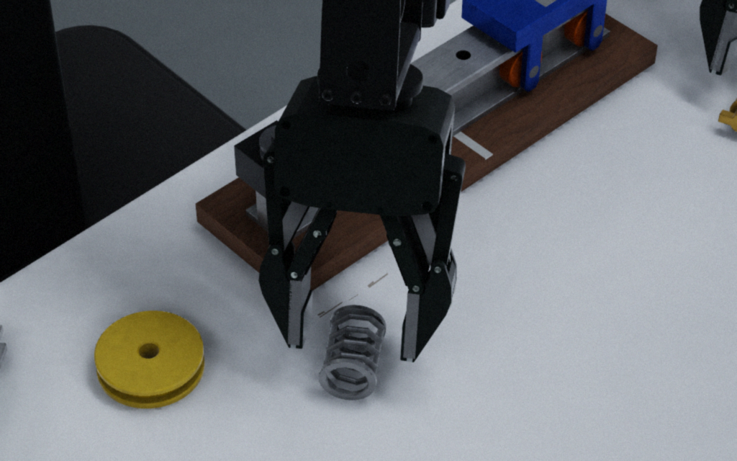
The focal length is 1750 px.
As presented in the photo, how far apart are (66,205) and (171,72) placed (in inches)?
10.65

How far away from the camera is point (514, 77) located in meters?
1.02

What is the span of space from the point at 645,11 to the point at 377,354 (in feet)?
1.16

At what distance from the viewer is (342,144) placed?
0.81 m

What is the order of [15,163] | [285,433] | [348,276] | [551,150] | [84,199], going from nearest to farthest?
[285,433], [348,276], [551,150], [15,163], [84,199]

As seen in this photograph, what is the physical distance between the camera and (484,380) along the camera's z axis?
90.3 centimetres

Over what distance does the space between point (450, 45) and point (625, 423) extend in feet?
0.83

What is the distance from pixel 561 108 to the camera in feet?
3.38

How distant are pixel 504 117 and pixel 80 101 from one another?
944 mm

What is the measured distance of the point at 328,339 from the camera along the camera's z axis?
896 mm

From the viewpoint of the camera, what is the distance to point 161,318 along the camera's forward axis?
2.998 feet

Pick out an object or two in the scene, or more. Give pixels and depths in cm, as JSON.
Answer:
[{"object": "spring", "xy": [337, 361], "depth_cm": 87.4}, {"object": "sheave", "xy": [160, 363], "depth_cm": 89.2}]

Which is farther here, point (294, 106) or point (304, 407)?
point (304, 407)

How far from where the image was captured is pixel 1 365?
910mm

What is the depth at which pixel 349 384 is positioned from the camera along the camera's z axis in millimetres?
902

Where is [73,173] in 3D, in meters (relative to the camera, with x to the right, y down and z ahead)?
(-0.285, -0.055, 1.689)

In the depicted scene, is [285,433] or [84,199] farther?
[84,199]

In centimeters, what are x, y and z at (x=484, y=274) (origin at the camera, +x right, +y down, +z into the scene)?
(6.4, 2.4, 95.7)
